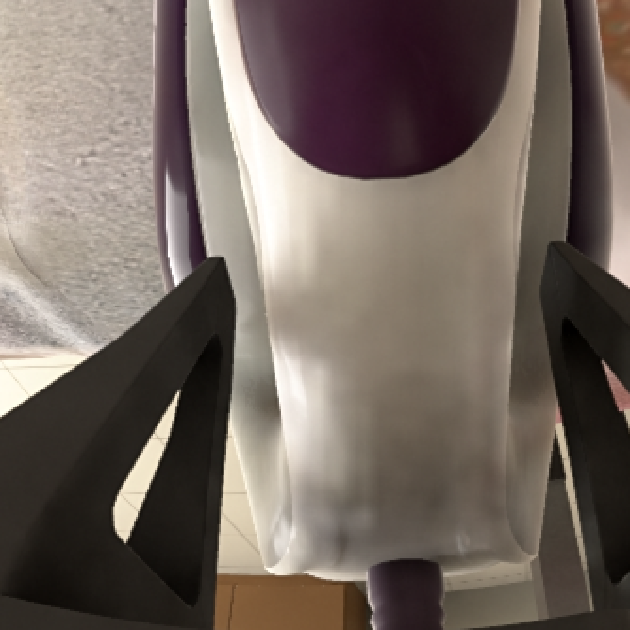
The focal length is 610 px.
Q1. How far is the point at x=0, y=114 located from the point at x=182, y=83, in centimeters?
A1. They're about 14.5 centimeters apart.

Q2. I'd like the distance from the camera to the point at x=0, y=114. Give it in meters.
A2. It's 0.221 meters away.

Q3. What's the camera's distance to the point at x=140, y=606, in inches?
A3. Roughly 2.9 inches.

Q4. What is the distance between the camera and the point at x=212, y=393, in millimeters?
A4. 108 millimeters from the camera.

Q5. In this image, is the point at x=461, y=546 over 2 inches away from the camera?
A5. Yep.

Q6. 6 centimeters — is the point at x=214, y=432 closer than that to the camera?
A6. Nope.

